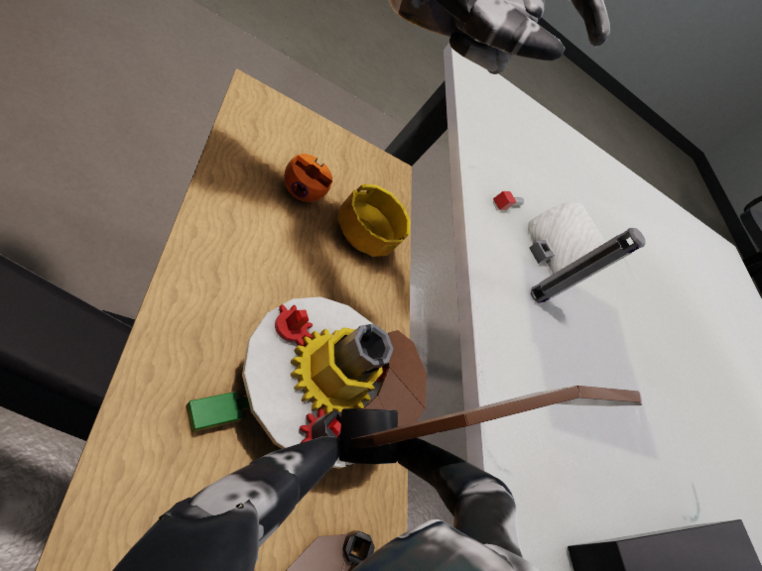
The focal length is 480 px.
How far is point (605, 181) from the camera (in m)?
0.746
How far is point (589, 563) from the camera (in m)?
0.324
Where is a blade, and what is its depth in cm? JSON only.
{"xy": [360, 440], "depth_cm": 15.4}
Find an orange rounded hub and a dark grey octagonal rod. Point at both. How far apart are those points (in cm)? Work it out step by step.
Orange rounded hub: pixel (301, 186), depth ≈ 47.2 cm
Dark grey octagonal rod: pixel (570, 277), depth ≈ 43.8 cm
Offset in the image plane ≈ 26.7 cm
Depth offset = 47.2 − 43.8 = 3.4 cm
Total distance = √(offset in the image plane² + depth offset²) = √(26.7² + 3.4²) = 26.9 cm
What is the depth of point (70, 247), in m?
0.998
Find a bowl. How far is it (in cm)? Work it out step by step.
Pixel: (370, 224)
Opposite edges: (348, 196), (397, 245)
Apparent span = √((397 − 348)² + (245 − 196)²) = 69 px
Real span ≈ 6.8 cm
Distance from the camera = focal length × real span / apparent span = 480 × 6.8 / 69 = 47.3 cm
